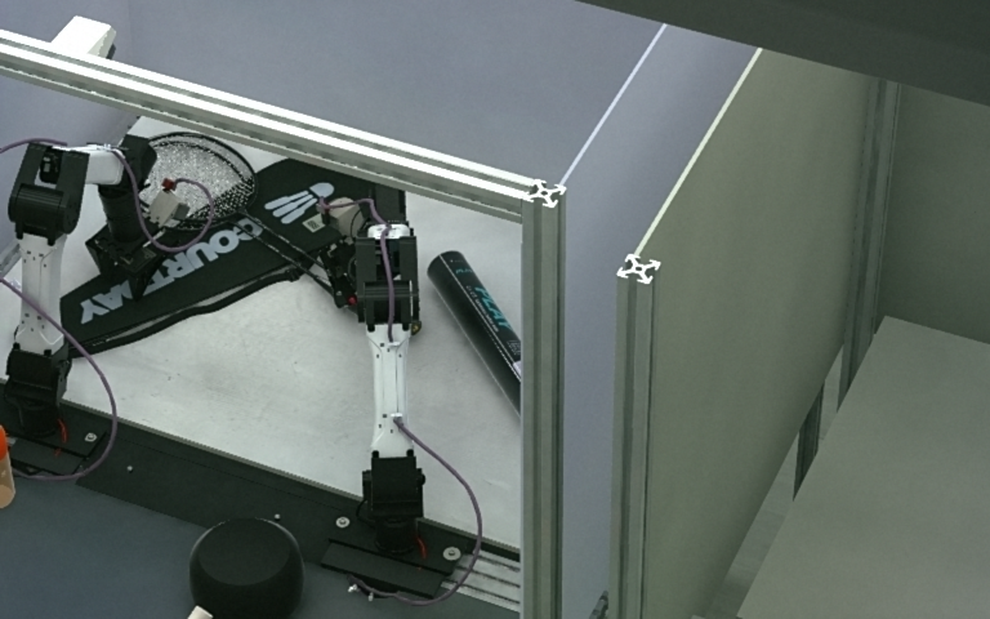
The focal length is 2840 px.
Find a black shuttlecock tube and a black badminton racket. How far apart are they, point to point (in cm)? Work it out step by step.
Black shuttlecock tube: at (489, 338), depth ≈ 447.6 cm
Black badminton racket: at (208, 138), depth ≈ 491.1 cm
Difference in the image plane ≈ 59.4 cm
Depth difference = 491.1 − 447.6 = 43.5 cm
Straight-line distance = √(difference in the image plane² + depth difference²) = √(59.4² + 43.5²) = 73.6 cm
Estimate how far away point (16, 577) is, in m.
4.198
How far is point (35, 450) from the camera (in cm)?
438.2
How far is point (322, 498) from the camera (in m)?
4.307
